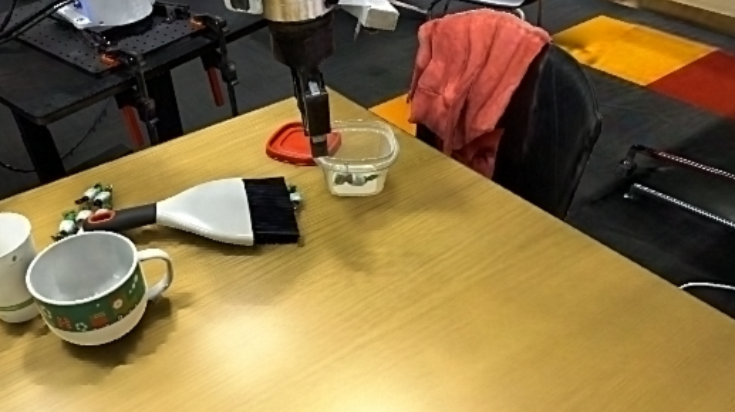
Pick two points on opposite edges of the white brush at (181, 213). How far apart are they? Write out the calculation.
Actual span: about 27.7 cm
Edge pixels: (88, 216), (292, 210)
Span in pixels = sqrt((292 - 88)^2 + (216 - 210)^2) = 204 px
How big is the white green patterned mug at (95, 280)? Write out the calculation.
Actual span: about 12.6 cm
Edge pixels: (49, 327), (133, 243)
Span in pixels = sqrt((133 - 49)^2 + (327 - 243)^2) = 119 px
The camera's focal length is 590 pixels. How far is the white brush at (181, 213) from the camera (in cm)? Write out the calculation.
Distance from the camera = focal length * actual span / span in pixels = 590 * 27.7 / 204 = 80.1 cm
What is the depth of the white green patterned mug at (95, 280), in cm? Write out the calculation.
Distance from the camera = focal length * actual span / span in pixels = 590 * 12.6 / 119 = 62.5 cm
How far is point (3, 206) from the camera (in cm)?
88.6
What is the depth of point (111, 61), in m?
1.077
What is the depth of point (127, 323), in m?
0.647
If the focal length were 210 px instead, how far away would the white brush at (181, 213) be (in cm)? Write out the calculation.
Distance from the camera = focal length * actual span / span in pixels = 210 * 27.7 / 204 = 28.5 cm
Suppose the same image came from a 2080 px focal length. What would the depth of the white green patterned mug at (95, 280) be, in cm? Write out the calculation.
Distance from the camera = focal length * actual span / span in pixels = 2080 * 12.6 / 119 = 220.2 cm
